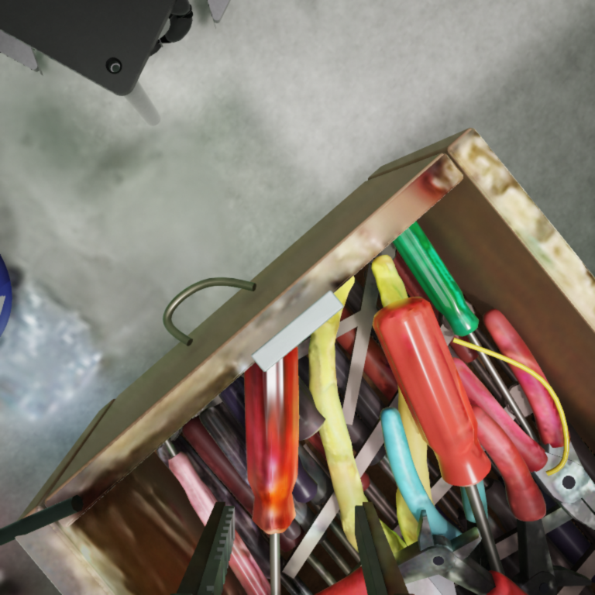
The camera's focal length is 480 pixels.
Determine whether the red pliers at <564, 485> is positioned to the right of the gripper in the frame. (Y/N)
Y
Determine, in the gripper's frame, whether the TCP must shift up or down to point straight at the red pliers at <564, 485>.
Down
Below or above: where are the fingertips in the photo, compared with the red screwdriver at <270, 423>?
Below
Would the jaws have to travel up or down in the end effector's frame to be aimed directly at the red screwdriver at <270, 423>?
Up
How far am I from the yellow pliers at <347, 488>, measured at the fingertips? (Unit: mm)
About 72 mm
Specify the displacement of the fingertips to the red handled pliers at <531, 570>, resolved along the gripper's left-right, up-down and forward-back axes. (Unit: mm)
120 mm to the right; 61 mm down; 62 mm forward
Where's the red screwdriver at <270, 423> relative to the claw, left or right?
Left
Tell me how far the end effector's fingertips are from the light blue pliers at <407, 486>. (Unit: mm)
About 69 mm
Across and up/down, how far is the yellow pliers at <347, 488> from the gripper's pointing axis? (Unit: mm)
27 mm to the right; 19 mm down
